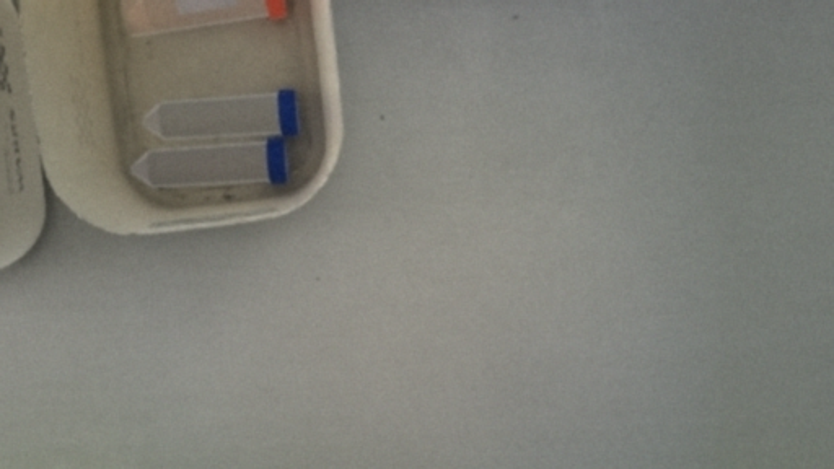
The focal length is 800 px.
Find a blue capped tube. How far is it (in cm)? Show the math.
Position in the image: (253, 168)
Edges: (130, 171), (266, 161)
Size in pixels = √((266 − 130)² + (171 − 161)²) = 136 px
Real size ≈ 10.1 cm
Distance from the camera = focal length × real size ÷ size in pixels = 800 × 10.1 ÷ 136 = 59.4 cm
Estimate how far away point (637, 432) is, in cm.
65.4
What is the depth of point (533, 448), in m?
0.645
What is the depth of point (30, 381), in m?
0.602
